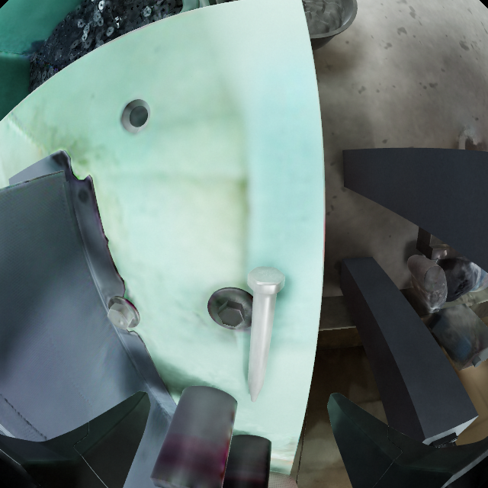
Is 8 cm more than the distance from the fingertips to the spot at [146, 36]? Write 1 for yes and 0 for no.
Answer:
0
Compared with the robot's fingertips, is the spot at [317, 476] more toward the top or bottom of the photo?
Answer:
bottom
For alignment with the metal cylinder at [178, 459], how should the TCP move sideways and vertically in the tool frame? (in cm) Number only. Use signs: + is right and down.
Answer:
-4.2, 7.1
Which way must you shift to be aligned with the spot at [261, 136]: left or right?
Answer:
right
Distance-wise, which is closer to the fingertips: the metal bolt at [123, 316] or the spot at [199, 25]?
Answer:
metal bolt at [123, 316]
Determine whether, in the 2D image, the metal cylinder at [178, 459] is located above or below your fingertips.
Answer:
below
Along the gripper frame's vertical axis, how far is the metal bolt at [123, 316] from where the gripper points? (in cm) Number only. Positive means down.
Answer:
-2.1
